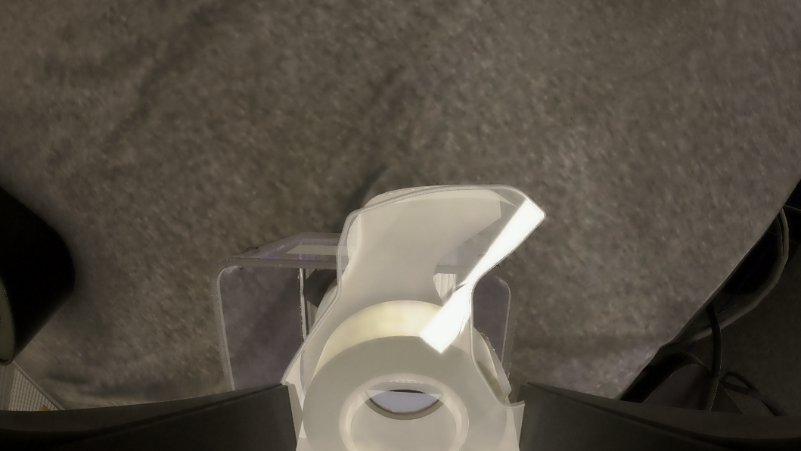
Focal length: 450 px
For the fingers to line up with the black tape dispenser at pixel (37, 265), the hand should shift 7.9in left.
